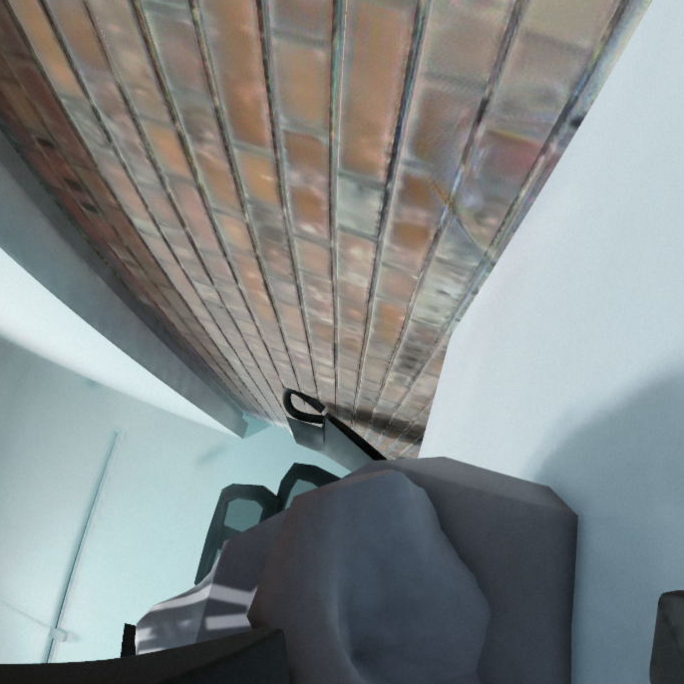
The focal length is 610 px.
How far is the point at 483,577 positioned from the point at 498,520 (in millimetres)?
23

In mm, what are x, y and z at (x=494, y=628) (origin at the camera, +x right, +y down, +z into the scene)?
(47, 97, 186)

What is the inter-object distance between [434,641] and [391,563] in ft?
0.109

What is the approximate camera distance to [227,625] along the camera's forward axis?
17.3cm

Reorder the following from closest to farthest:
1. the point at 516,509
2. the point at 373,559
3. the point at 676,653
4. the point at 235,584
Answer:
the point at 676,653 → the point at 373,559 → the point at 235,584 → the point at 516,509

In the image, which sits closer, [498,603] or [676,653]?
[676,653]

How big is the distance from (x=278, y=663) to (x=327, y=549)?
5.4cm

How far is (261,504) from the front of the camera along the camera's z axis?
162.4 cm

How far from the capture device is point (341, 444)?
195.7cm

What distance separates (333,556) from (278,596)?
3.7 cm

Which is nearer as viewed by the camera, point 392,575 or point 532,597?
point 392,575

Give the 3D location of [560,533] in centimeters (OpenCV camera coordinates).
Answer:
(7.8, 7.4, 21.1)

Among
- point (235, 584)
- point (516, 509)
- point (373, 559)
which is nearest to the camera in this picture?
point (373, 559)

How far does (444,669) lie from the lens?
0.169m

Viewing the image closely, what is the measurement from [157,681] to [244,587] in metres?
0.155

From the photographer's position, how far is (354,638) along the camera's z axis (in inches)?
6.13

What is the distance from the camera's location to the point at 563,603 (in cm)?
19.4

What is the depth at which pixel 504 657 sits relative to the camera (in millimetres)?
178

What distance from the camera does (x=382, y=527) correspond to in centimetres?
16.0

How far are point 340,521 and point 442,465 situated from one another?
12.2 centimetres

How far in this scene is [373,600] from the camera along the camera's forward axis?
0.160 metres

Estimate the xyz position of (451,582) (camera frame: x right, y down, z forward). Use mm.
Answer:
(33, 79, 186)
